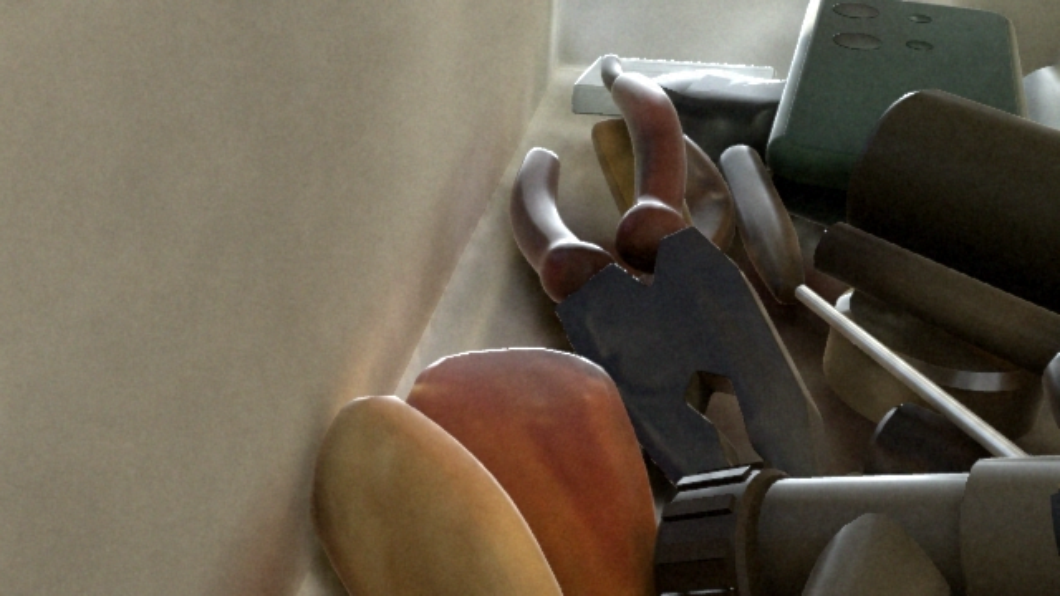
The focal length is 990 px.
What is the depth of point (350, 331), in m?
0.204
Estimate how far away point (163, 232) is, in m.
0.119
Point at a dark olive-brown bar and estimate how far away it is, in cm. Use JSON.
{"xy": [948, 288], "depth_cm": 23.8}
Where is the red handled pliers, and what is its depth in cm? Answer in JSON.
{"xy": [668, 396], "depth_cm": 22.2}
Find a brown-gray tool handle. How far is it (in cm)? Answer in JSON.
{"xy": [749, 197], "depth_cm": 31.8}
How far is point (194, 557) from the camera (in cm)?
14.0
